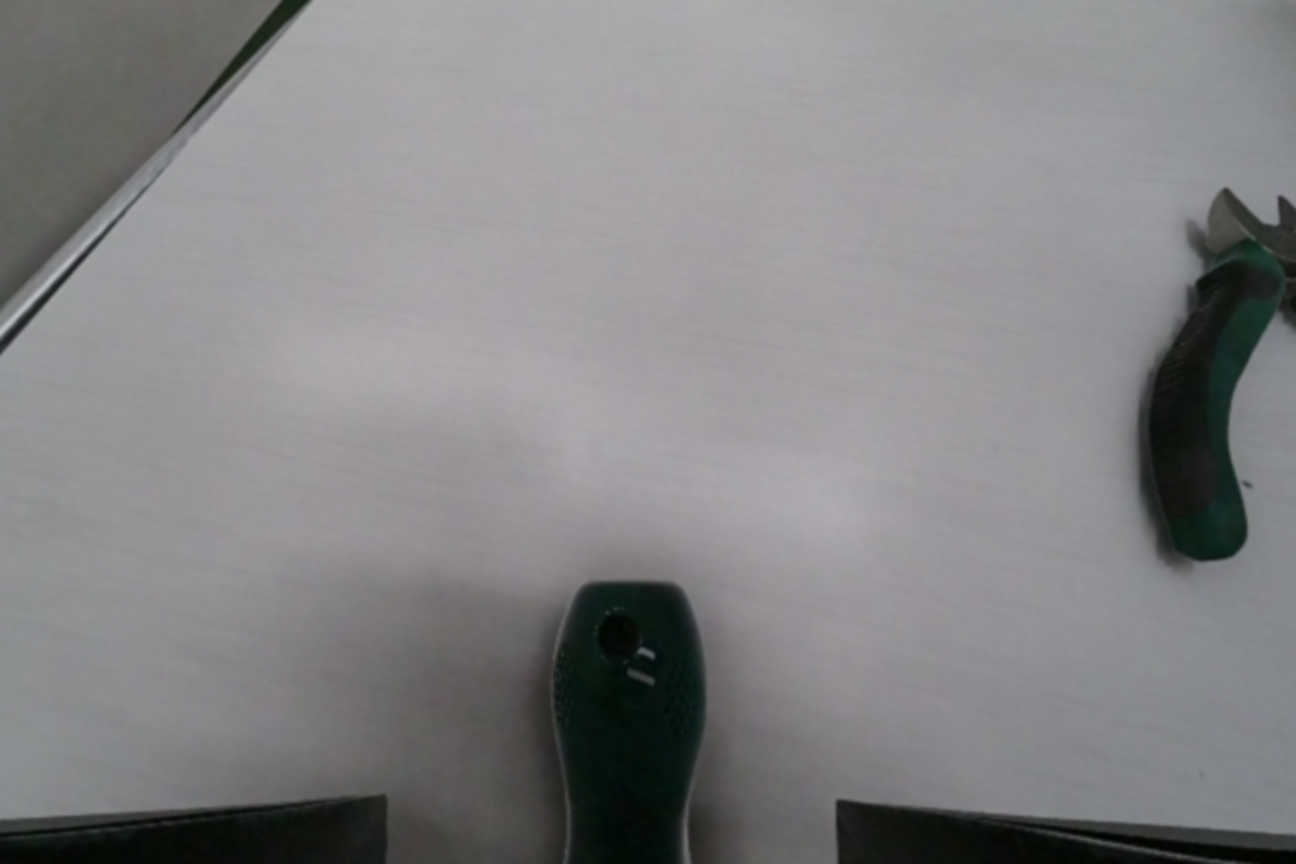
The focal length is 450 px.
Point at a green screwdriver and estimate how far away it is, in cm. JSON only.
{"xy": [640, 772], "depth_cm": 8.4}
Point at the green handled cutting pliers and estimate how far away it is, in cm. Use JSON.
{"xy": [1204, 499], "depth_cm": 12.4}
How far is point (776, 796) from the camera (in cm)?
10.8
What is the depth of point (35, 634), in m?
0.12
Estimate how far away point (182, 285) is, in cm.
17.7
